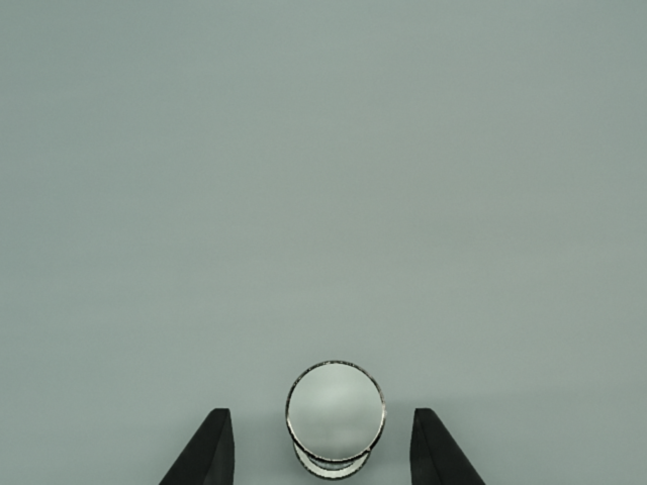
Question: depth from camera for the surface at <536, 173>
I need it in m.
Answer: 0.168

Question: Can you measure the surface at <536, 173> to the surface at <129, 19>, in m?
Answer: 0.135

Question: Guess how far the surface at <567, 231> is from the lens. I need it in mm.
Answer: 162

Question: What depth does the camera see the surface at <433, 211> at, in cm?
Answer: 16.4

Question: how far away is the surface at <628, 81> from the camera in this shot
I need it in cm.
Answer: 18.0

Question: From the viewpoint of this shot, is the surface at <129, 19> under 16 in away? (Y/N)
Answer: Y

